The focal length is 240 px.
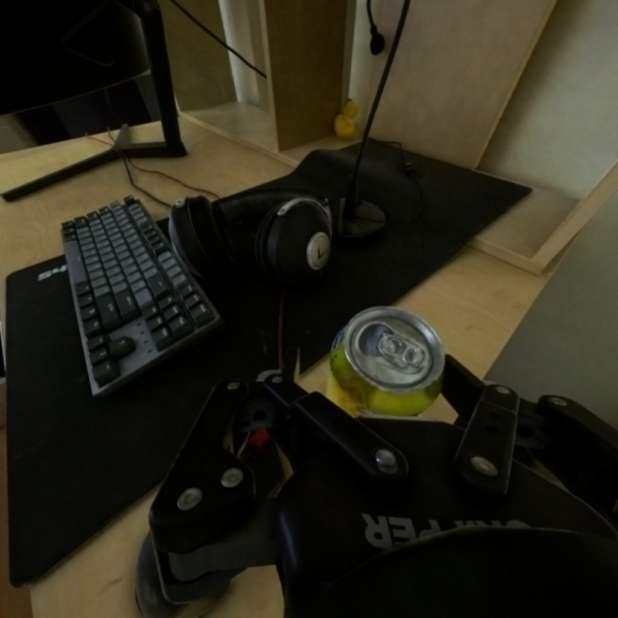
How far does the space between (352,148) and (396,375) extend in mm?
657

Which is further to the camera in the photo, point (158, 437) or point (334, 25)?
point (334, 25)

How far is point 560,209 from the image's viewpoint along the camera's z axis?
0.419 metres

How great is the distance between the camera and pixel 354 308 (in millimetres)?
302

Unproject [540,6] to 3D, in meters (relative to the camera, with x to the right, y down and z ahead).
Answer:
(0.341, -0.446, 0.355)

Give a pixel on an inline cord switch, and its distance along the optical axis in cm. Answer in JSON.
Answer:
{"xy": [407, 169], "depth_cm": 49.7}

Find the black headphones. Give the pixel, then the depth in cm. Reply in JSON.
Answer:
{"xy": [196, 232], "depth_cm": 26.2}

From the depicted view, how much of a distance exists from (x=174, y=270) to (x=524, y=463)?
1.209 m

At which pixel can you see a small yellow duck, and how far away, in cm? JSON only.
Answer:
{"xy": [350, 107], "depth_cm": 61.1}

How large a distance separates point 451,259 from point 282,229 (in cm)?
26.7

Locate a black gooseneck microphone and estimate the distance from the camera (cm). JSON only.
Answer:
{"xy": [350, 227], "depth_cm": 37.7}

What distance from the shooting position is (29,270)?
1.187 feet

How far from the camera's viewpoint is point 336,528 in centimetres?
5.4

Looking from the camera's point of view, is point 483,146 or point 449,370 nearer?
point 449,370

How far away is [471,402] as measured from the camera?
116mm

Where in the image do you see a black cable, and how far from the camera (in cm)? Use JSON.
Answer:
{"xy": [185, 11], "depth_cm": 47.8}

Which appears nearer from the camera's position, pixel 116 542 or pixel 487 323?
pixel 116 542

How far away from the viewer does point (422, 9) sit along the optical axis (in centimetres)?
44.7

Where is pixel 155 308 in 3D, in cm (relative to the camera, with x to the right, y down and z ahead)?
(-17.0, 0.0, 26.6)

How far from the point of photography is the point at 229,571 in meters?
0.062

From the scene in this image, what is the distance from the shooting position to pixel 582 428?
0.281 feet

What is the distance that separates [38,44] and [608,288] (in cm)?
128.0
